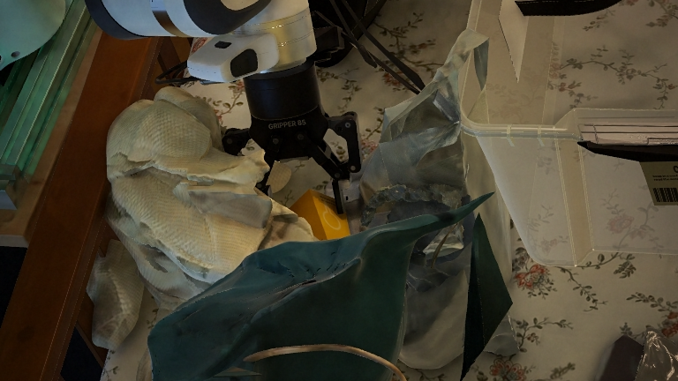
Operator: distance from camera to pixel (2, 296)?
Robot: 233 centimetres
Operator: What is the depth value of pixel (450, 111)?
Robot: 128 centimetres
Operator: Going by depth from the camera, is pixel (53, 310) the nearer one relative to pixel (295, 280)?
Robot: no
Operator: i need the depth for pixel (94, 252)
Robot: 157 centimetres
Operator: Does pixel (377, 275) lie beyond 260 centimetres of the camera?
Robot: no
Operator: Is the camera more than 300 centimetres away from pixel (243, 205)?
Robot: no
